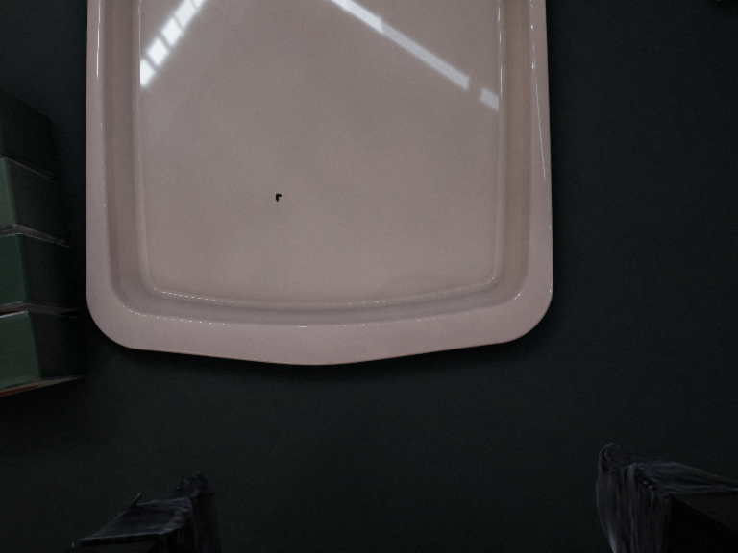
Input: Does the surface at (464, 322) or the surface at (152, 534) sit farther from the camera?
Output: It would be the surface at (464, 322).
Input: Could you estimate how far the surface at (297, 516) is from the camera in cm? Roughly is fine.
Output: I'd say 25 cm.
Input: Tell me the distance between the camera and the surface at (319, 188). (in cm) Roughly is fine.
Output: 26 cm or so.
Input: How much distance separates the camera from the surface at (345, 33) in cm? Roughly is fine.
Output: Estimated at 26 cm.
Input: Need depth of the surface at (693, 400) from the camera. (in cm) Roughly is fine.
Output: Close to 25 cm.
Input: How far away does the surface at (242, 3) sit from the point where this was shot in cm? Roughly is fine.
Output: Somewhere near 26 cm.
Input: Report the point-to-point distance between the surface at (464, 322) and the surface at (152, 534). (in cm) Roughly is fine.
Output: Around 15 cm, point to point.
